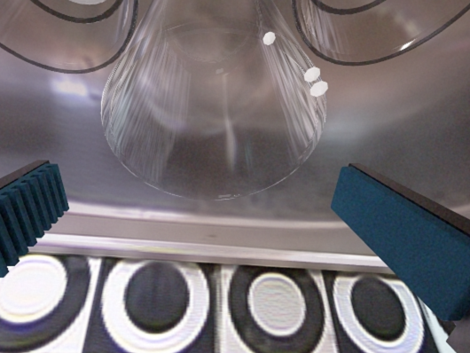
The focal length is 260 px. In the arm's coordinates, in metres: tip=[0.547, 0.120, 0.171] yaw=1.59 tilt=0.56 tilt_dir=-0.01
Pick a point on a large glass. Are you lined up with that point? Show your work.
Large glass: at (246, 69)
Where the gripper would land: (203, 41)
Error right in the image ≈ 0.023 m
Error up in the image ≈ -0.007 m
Image right, in the arm's axes = (cos(yaw), sin(yaw)) = (cos(1.59), sin(1.59)) = (-0.019, 1.000)
Image up, in the arm's axes = (-sin(yaw), cos(yaw)) = (-1.000, -0.019)
Move = error right × image right + error up × image up = 0.023 × (-0.019, 1.000) + (-0.007) × (-1.000, -0.019) = (0.007, 0.023) m
Goal = tip + move = (0.547, 0.120) + (0.007, 0.023) = (0.554, 0.143) m
Length of the move = √(0.007² + 0.023²) = 0.024 m
Lined up (within 0.02 m)? 0.024 ≥ 0.02, so no
